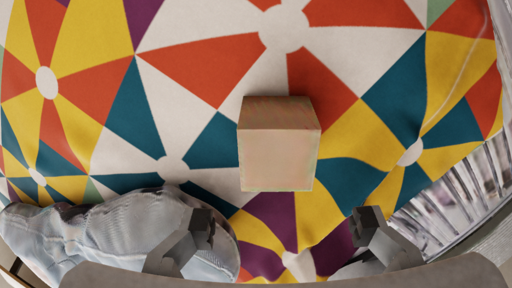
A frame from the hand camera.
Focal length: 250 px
1. If the gripper were to line up with the light wooden cube located at (x=295, y=132), would it shift left or right?
Right
2. So is the spot at pixel (x=327, y=258) left of the fingers, or right of them?
Right
3. Give me the side offset to the spot at pixel (x=471, y=92), measured from the fingertips. In centimetres, please.
22.4 cm to the right
4. how far forward must the claw go to be level with the light wooden cube located at (x=295, y=132)
In centimetres, please.
Roughly 5.8 cm
5. Measured only along the gripper's pointing direction, how far away from the fingertips is the spot at pixel (x=471, y=92)? In centimetres, please.
Roughly 11.8 cm
